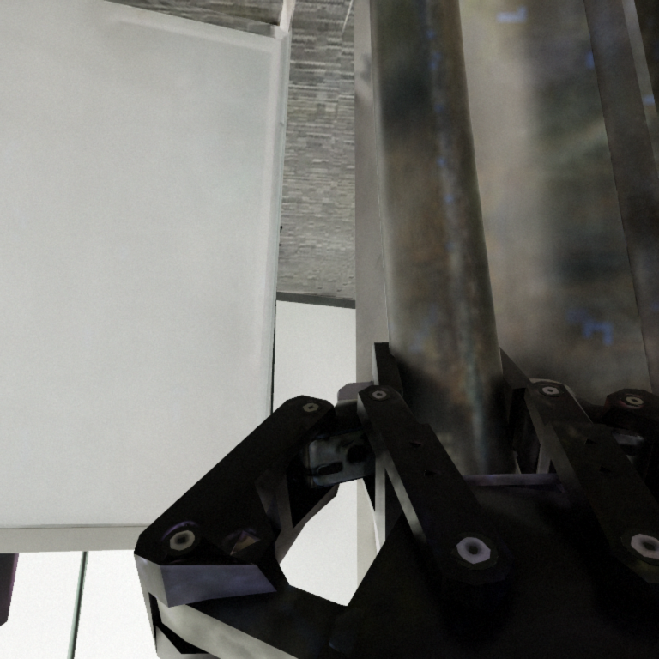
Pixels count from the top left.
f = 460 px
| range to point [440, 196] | 145 mm. |
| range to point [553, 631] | 65 mm. |
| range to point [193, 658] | 80 mm. |
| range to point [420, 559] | 77 mm. |
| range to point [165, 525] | 82 mm. |
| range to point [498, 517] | 84 mm. |
